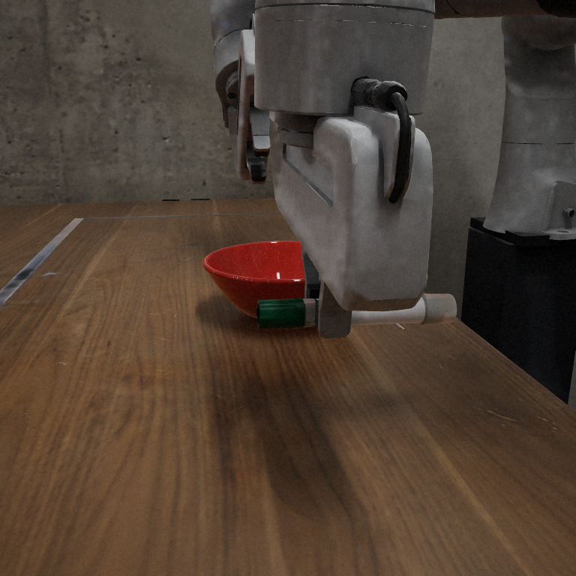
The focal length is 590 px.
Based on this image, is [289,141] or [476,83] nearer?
[289,141]

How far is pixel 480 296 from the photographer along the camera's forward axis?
101.0 cm

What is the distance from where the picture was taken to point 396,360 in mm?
481

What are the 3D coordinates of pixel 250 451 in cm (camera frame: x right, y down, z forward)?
(-2.3, 9.8, 35.2)

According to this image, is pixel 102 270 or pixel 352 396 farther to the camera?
pixel 102 270

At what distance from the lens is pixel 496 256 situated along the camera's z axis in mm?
948

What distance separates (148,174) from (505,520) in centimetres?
121.2

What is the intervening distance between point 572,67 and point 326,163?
83.4 cm

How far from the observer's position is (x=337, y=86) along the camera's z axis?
0.860 feet

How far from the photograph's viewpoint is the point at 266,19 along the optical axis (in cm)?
27.2

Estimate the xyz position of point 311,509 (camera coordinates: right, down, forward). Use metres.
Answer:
(0.012, 0.113, 0.300)

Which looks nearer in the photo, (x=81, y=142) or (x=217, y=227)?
(x=217, y=227)

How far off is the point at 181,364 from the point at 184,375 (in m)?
0.022

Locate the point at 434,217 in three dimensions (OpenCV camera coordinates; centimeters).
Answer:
(37.2, -17.8, 148.6)

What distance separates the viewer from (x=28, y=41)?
1.248m

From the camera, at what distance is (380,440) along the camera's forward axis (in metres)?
0.363

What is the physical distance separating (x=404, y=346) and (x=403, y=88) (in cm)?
31.9

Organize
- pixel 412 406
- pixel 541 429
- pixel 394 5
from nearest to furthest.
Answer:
pixel 394 5, pixel 541 429, pixel 412 406

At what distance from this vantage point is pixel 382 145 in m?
0.226

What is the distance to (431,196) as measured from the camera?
0.759 feet

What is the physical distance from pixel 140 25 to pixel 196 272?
78.2 cm

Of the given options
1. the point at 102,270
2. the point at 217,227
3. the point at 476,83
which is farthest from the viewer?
the point at 476,83

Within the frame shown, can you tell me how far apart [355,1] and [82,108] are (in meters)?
1.189
